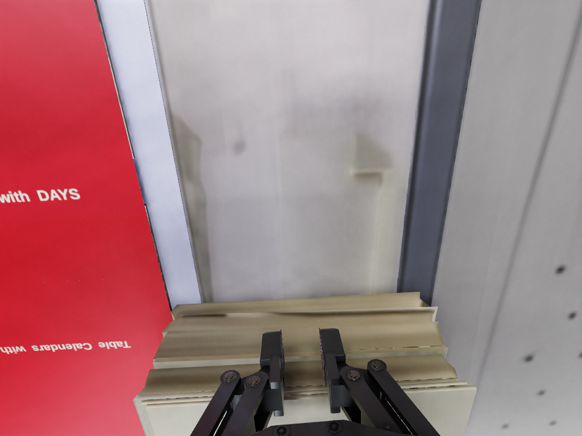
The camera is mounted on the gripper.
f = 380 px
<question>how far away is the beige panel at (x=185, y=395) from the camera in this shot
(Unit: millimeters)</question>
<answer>187 millimeters</answer>
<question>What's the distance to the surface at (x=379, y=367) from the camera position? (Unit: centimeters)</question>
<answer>14.5 centimeters</answer>
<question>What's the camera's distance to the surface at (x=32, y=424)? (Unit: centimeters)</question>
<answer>29.7 centimeters</answer>
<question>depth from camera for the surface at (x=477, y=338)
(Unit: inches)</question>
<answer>10.6 inches</answer>
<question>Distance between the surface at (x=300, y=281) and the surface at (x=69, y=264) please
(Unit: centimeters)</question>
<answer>14.0 centimeters</answer>
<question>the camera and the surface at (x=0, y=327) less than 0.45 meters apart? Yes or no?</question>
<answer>Yes</answer>
